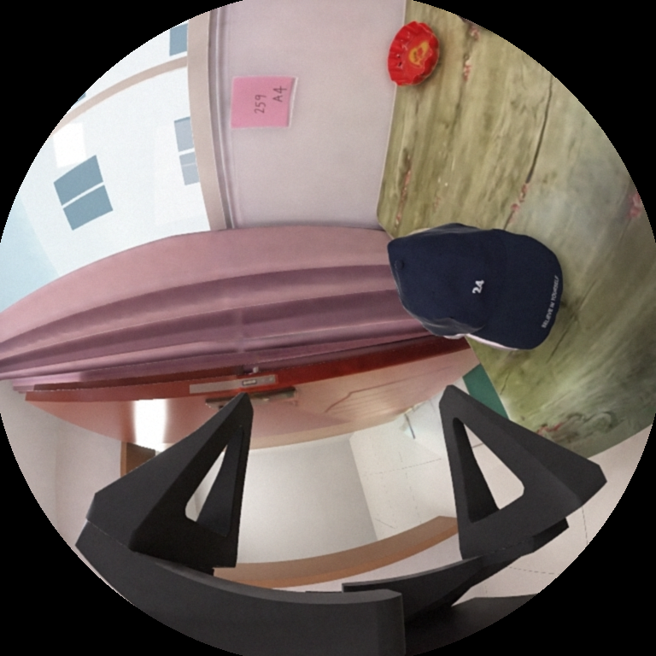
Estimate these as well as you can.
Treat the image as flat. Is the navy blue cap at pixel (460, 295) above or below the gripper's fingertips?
above
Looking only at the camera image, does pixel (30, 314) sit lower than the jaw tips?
no
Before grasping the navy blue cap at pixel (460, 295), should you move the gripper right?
yes
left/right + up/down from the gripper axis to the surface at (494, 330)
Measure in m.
0.210m to the right / 0.058m down
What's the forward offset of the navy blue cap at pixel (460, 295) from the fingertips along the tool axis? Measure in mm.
about 177mm
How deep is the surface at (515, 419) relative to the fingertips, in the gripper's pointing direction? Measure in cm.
about 9.1cm
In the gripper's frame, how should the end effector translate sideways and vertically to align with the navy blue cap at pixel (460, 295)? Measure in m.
0.159m to the right / 0.022m down
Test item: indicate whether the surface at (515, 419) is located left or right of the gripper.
right
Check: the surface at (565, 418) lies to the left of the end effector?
no
